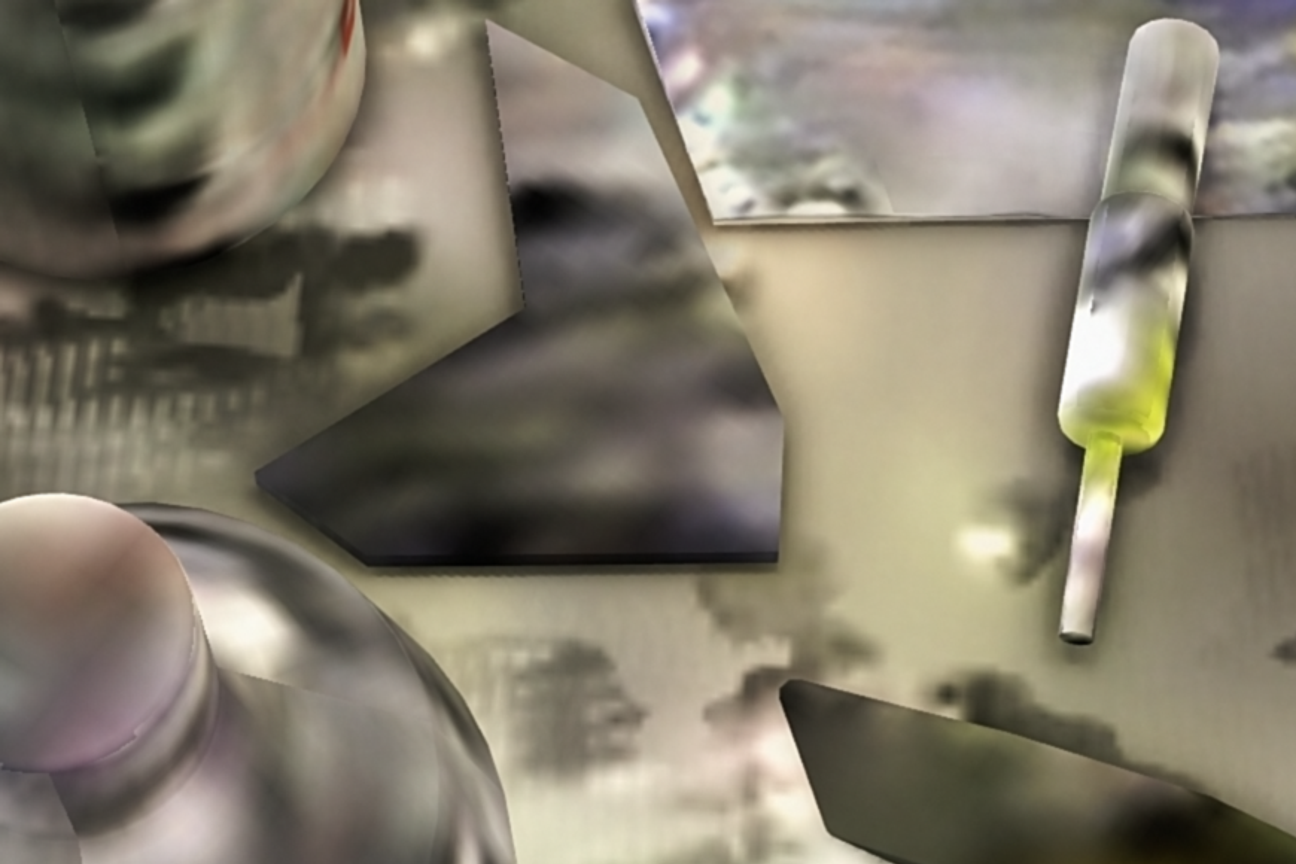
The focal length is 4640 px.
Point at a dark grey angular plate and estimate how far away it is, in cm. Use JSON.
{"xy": [678, 425], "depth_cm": 78.8}
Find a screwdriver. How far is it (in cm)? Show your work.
Location: (1159, 106)
Endpoints: (1073, 323), (1176, 340)
Span in the image = √((1176 − 1073)² + (340 − 323)²) = 104 px
Real span ≈ 1.8 cm
Depth = focal length × real span ÷ span in the image = 4640 × 1.8 ÷ 104 = 80.3 cm
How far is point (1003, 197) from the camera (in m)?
0.809
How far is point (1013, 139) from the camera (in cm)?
81.4
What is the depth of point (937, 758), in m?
0.762
